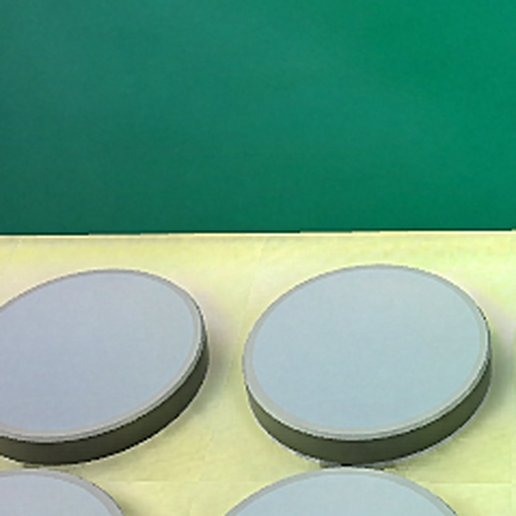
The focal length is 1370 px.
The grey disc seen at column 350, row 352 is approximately 2.6 cm in width.
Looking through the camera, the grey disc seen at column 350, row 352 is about 14.7 cm away.
